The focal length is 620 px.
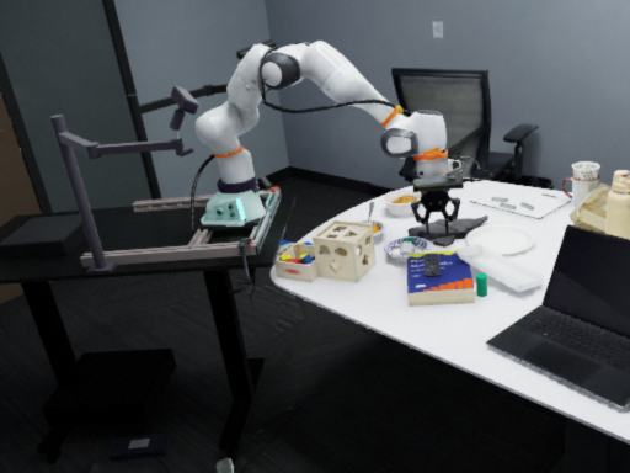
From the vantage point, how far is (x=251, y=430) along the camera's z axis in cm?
248.7

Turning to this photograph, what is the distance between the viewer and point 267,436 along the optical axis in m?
2.44

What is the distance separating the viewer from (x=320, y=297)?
6.059 feet

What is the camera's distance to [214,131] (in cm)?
191.9

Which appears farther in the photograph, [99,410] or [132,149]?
[99,410]

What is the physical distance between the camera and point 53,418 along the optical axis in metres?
2.51

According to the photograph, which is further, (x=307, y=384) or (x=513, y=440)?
(x=307, y=384)

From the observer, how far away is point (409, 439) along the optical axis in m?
2.33

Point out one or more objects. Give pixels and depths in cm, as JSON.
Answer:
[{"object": "translucent plastic tray", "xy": [487, 264], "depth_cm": 182.6}, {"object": "wooden shape sorter cube", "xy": [327, 249], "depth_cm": 197.8}, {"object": "wooden box", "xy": [288, 271], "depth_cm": 196.3}, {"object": "white rectangular board", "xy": [516, 198], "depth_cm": 229.8}]

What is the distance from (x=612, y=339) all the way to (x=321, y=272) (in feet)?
2.78

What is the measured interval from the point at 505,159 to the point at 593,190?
1450 mm

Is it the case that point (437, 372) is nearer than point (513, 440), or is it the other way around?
point (513, 440)

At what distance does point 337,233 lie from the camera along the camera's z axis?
6.343 feet

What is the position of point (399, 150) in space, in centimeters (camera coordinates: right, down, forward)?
(23.1, -23.4, 169.7)

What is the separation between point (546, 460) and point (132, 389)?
1600mm

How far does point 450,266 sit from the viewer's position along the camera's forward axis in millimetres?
1815

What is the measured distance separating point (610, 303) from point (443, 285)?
1.389 ft

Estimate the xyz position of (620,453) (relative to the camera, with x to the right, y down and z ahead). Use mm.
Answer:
(840, 597, 1705)
